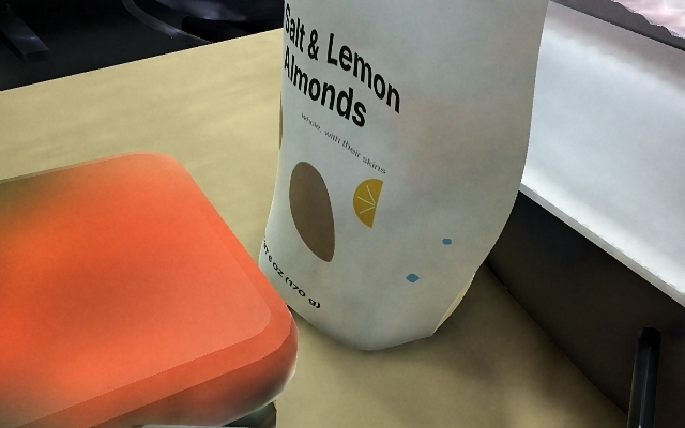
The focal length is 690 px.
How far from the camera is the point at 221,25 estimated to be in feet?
4.898

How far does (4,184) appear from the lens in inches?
6.49

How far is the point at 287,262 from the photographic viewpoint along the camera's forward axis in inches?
9.98

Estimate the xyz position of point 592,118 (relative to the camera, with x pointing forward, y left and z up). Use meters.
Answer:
(0.228, -0.082, 0.032)

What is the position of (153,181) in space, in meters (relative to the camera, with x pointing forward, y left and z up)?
(0.171, 0.047, 0.008)

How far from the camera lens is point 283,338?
13.6 centimetres

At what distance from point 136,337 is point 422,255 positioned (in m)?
0.107

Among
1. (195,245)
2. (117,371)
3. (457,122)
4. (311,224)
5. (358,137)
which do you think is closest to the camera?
(117,371)

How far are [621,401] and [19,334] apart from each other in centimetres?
19.4

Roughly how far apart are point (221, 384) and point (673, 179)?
147 millimetres

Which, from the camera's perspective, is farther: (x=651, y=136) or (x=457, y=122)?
(x=651, y=136)

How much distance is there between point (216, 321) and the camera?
0.136 meters

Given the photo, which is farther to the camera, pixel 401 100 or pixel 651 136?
pixel 651 136

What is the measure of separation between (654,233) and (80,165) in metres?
0.161

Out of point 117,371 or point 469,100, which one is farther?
point 469,100

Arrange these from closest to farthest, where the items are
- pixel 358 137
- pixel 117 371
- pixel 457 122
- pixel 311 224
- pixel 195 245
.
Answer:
pixel 117 371, pixel 195 245, pixel 457 122, pixel 358 137, pixel 311 224

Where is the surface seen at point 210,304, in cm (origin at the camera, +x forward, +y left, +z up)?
(13.9, 2.7, -1.8)

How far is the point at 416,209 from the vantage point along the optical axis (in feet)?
0.667

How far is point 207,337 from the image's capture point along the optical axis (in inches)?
5.20

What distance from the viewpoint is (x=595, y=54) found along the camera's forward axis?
0.235 meters

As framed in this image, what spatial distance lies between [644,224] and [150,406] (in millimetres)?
152

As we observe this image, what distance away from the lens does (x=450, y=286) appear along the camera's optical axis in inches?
8.97
